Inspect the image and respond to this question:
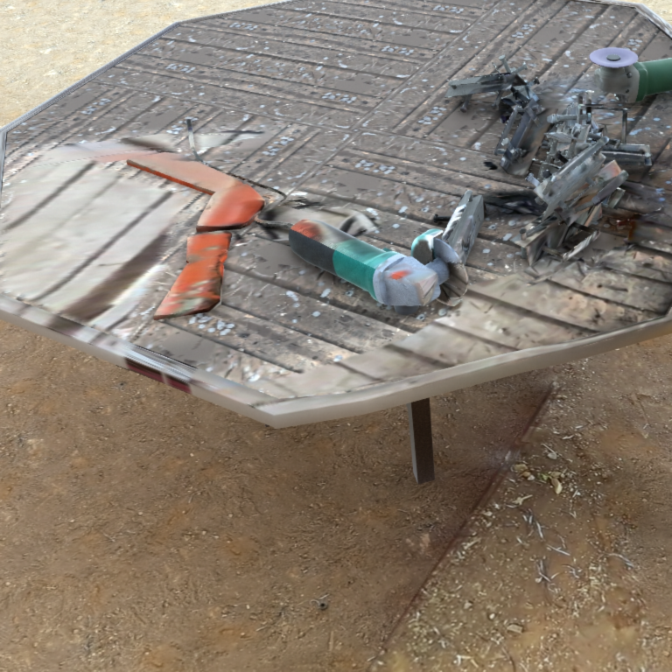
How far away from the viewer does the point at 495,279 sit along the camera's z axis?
1.509m

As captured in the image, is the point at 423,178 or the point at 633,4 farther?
the point at 633,4

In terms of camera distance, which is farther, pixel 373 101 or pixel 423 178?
pixel 373 101

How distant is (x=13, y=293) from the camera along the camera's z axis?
5.343 feet

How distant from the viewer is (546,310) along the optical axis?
4.745 ft

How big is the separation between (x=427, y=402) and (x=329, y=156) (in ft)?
1.782

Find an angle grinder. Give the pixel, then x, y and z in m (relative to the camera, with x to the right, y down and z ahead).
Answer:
(426,262), at (0.135, -0.109, 1.446)

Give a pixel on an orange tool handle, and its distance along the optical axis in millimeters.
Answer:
(240,211), 1711 millimeters

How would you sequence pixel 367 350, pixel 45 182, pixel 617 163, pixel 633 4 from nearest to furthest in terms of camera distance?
pixel 367 350, pixel 617 163, pixel 45 182, pixel 633 4

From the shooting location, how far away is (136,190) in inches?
72.34

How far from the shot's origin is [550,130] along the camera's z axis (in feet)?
5.642

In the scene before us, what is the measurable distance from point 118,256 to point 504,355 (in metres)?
0.699

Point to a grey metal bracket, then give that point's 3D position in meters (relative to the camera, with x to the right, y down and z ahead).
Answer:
[533, 130], at (0.357, -0.371, 1.752)

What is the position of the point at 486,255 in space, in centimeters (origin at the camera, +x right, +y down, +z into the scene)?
(24.2, -13.0, 155.6)

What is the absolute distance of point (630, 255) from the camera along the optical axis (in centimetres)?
152.1

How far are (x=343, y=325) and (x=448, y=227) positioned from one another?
0.792ft

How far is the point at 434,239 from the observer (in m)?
1.428

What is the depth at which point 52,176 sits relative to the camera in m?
1.918

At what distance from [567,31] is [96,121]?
1.066 meters

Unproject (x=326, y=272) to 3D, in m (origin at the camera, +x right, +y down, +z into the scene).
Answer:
(-0.015, -0.103, 1.567)
